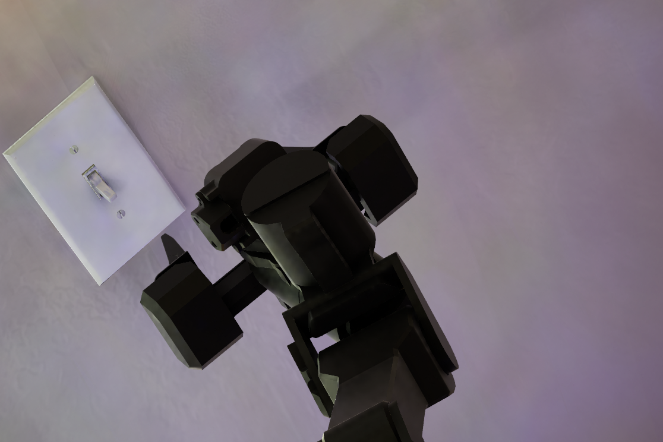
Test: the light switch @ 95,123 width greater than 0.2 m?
no
